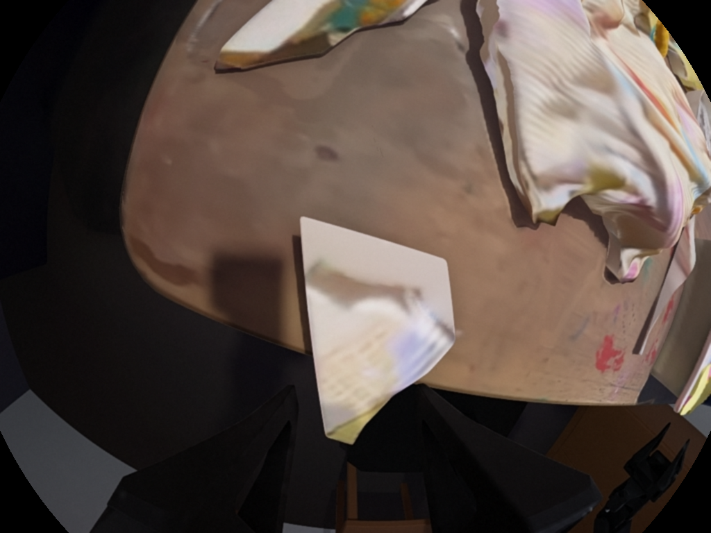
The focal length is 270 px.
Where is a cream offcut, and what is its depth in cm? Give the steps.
Location: (360, 343)
Edges: (310, 332), (453, 317)
Size in pixels = sqrt((453 - 310)^2 + (332 - 317)^2) = 144 px
Real size: about 4.9 cm
Depth = focal length * real size / size in pixels = 270 * 4.9 / 144 = 9.2 cm
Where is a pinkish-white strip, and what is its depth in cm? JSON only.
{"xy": [656, 314], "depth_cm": 12.0}
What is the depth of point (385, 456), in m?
0.776
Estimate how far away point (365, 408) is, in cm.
9.8
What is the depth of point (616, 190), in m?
0.071
